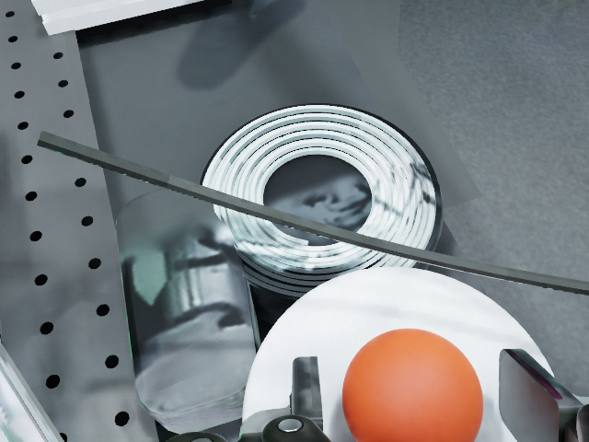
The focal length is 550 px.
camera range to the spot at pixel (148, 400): 20.8 cm
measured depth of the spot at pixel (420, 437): 13.9 cm
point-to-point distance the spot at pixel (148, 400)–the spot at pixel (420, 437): 11.2 cm
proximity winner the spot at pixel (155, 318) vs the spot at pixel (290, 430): the spot at pixel (290, 430)
